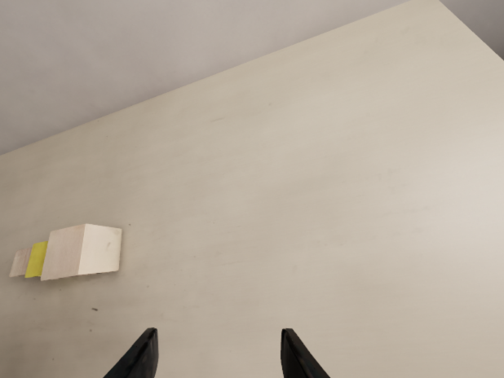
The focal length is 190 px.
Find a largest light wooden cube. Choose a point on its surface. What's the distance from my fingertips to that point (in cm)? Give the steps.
Where the fingertips would meet: pixel (219, 339), depth ≈ 10.6 cm
Largest light wooden cube: pixel (88, 239), depth ≈ 31.5 cm
Ahead = object depth − fingertip depth = 31.5 − 10.6 = 20.9 cm
Right of the fingertips ≈ -22.8 cm
Down from the fingertips ≈ 0.3 cm
Total distance = √(ahead² + right² + down²) = √(20.9² + (-22.8)² + 0.3²) = 30.9 cm
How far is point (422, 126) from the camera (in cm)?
29.7
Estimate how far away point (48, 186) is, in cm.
50.1
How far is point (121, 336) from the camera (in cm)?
31.7
